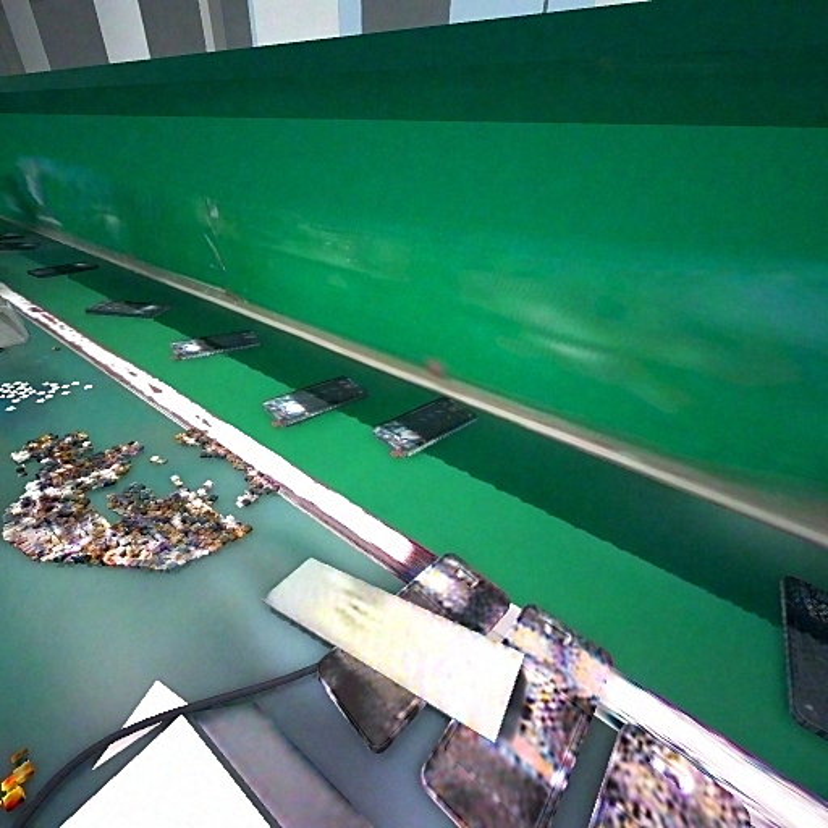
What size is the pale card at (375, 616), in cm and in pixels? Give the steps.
Physical size ≈ 21.8 cm
Edge pixels: (297, 569), (509, 699)
Apparent size = sqrt((509 - 297)^2 + (699 - 569)^2) = 249 px
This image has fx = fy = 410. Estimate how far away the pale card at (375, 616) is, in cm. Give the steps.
Distance from the camera = focal length * physical size / apparent size = 410 * 21.8 / 249 = 35.9 cm
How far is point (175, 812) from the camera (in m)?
0.263
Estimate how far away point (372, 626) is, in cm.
36.5
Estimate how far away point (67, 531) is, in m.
0.443
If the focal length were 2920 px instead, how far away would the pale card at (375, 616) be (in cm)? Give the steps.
Distance from the camera = focal length * physical size / apparent size = 2920 * 21.8 / 249 = 255.6 cm
